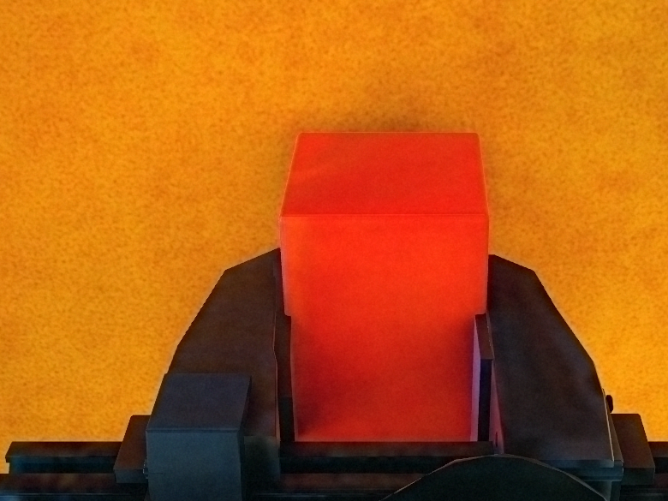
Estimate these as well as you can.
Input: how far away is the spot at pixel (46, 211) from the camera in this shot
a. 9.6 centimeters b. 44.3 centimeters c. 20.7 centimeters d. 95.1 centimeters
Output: c. 20.7 centimeters
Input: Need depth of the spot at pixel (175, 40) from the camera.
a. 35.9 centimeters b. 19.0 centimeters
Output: b. 19.0 centimeters
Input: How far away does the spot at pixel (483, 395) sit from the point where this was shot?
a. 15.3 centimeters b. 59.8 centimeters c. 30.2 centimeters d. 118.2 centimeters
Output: a. 15.3 centimeters
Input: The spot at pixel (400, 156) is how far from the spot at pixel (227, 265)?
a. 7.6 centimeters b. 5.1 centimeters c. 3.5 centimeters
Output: b. 5.1 centimeters
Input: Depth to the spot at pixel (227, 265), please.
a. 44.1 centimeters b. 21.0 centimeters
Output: b. 21.0 centimeters
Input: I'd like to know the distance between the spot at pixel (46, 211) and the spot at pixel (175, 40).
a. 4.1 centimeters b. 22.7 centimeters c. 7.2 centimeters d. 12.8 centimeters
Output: a. 4.1 centimeters
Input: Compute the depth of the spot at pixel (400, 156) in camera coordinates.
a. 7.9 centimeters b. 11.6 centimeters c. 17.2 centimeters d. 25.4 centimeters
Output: c. 17.2 centimeters
